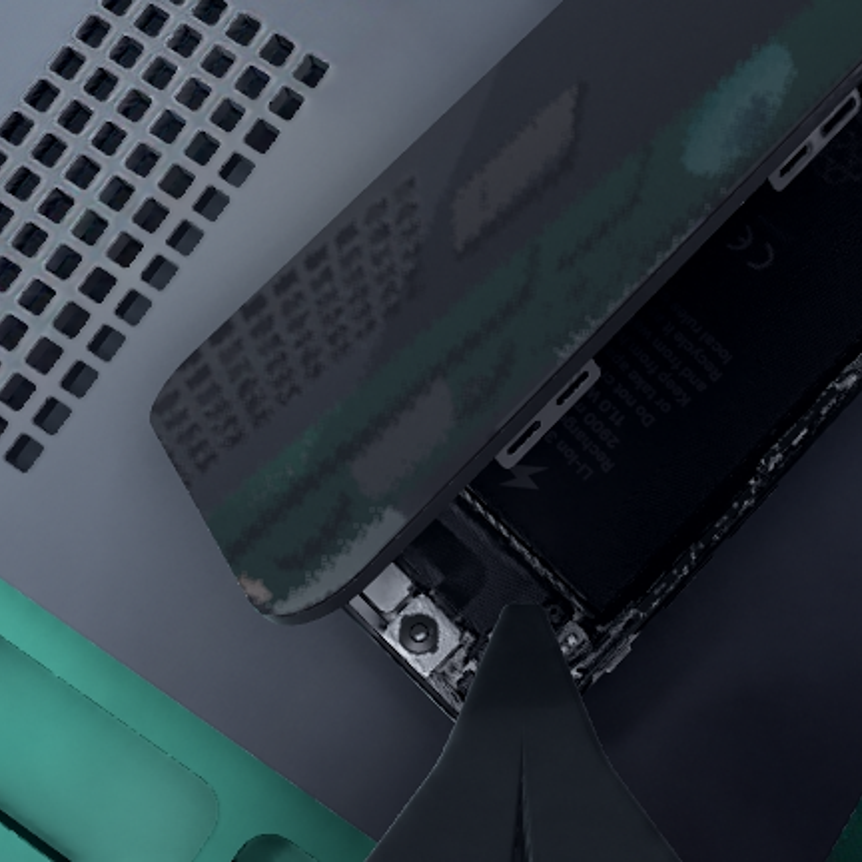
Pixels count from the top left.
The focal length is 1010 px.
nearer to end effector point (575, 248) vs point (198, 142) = Point (575, 248)
